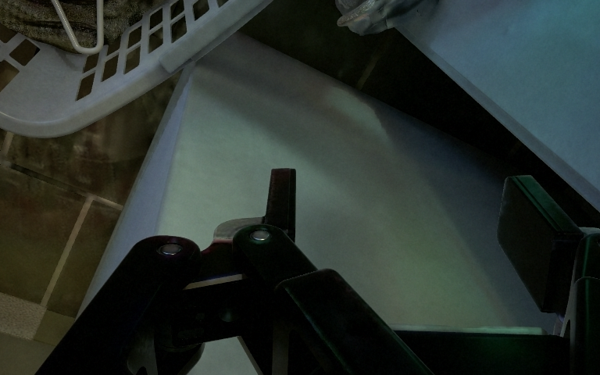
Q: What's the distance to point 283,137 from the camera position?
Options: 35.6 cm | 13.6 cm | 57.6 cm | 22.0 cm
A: 57.6 cm
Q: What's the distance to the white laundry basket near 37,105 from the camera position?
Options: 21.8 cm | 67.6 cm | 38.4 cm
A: 67.6 cm
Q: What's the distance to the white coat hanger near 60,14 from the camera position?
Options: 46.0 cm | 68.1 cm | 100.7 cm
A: 68.1 cm
